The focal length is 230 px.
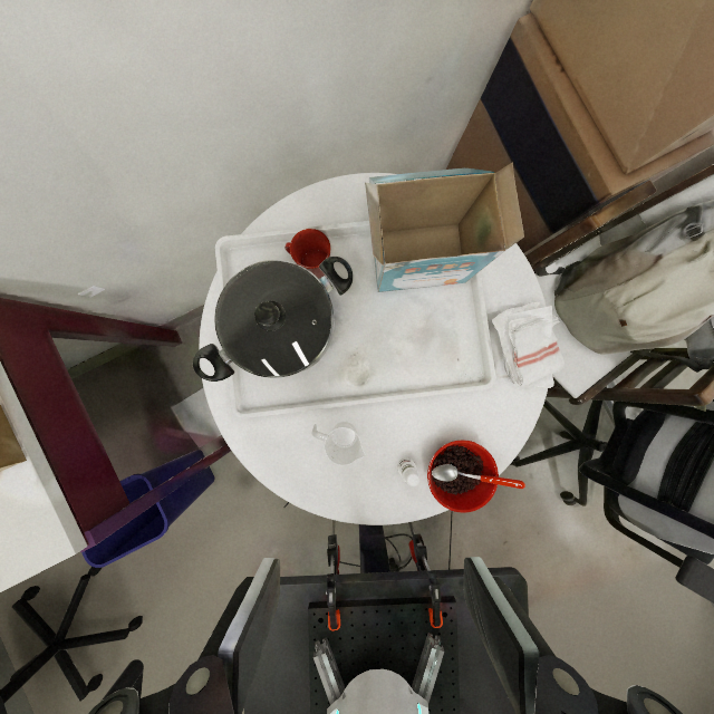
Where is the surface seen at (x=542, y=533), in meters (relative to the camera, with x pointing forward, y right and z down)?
(1.321, 1.065, 1.014)

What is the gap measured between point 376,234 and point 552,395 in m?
0.965

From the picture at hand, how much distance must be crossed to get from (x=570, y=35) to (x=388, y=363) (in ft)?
3.060

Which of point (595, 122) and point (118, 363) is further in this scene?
point (118, 363)

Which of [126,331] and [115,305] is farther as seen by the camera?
[126,331]

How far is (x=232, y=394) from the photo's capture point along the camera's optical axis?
0.553 metres

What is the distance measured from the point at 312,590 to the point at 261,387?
44.8 centimetres

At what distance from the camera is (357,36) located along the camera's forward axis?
520 mm

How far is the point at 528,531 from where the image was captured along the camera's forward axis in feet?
4.331

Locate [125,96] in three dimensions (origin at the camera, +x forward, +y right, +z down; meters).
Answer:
(0.445, -0.447, -0.503)

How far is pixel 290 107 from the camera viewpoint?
588 millimetres

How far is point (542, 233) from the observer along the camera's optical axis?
2.664ft

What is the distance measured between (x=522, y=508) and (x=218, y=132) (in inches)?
81.33

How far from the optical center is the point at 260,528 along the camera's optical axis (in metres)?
1.304

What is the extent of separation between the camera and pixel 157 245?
2.571 feet

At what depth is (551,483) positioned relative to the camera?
1.331 m

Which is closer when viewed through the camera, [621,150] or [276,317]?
[276,317]
